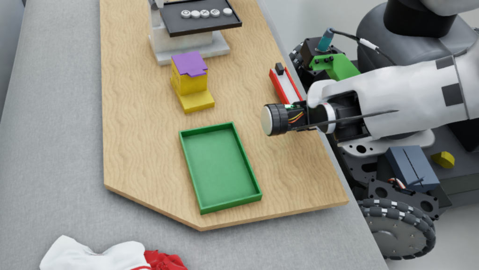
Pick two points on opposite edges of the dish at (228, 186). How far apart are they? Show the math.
Real span ≈ 8.6 cm
Opposite edges: (189, 174), (247, 157)
Span in the image = √((247 - 189)² + (174 - 157)²) = 60 px
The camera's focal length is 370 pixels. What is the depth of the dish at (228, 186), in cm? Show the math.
Distance = focal length × real span / span in the image = 370 × 8.6 / 60 = 53.0 cm
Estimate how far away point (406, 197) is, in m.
0.792
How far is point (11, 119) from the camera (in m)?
0.602
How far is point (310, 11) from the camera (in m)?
1.519
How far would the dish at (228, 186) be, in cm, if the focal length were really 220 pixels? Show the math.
Distance = focal length × real span / span in the image = 220 × 8.6 / 60 = 31.5 cm
